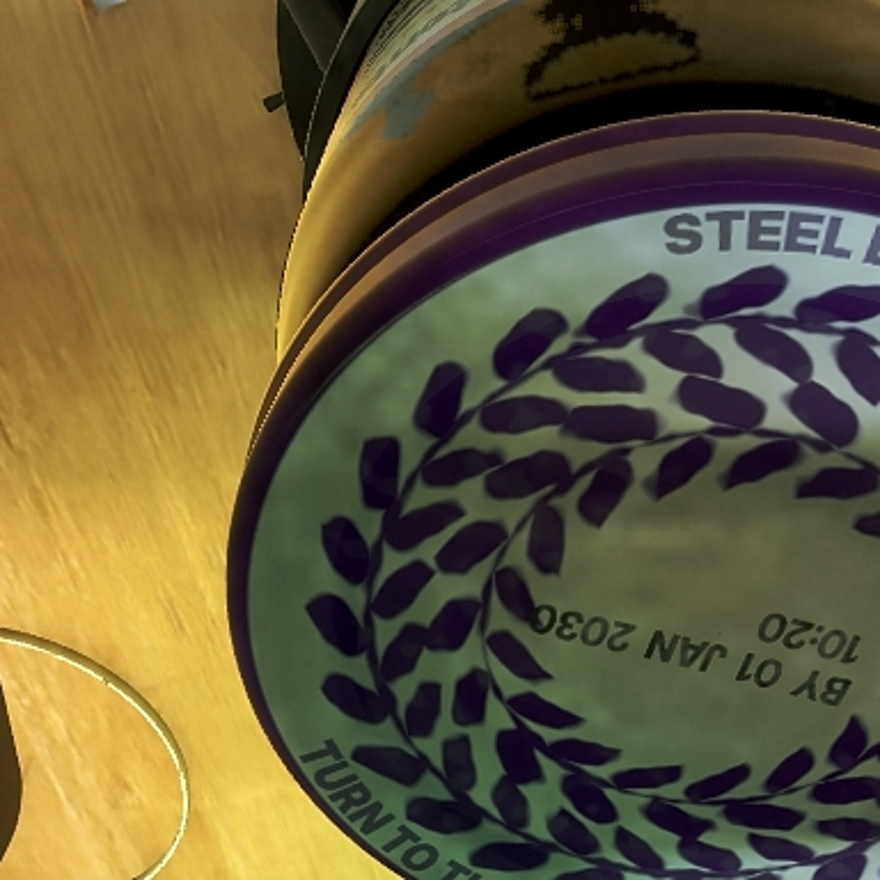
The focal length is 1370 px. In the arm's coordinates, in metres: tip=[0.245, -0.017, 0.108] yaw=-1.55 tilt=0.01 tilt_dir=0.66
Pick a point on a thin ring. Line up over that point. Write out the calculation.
Thin ring: at (72, 658)
Going straight down, the gripper lands at: (609, 78)
Error right in the picture ≈ -0.101 m
Error up in the picture ≈ -0.113 m
Picture right, in the arm's axes = (cos(yaw), sin(yaw)) = (cos(-1.55), sin(-1.55)) = (0.021, -1.000)
Picture up, in the arm's axes = (-sin(yaw), cos(yaw)) = (1.000, 0.021)
Move = error right × picture right + error up × picture up = -0.101 × (0.021, -1.000) + (-0.113) × (1.000, 0.021) = (-0.115, 0.099) m
Target = tip + move = (0.245, -0.017) + (-0.115, 0.099) = (0.130, 0.082) m
Distance to move = √((-0.115)² + 0.099²) = 0.152 m
Lined up to begin with (within 0.02 m)? 0.152 ≥ 0.02, so no
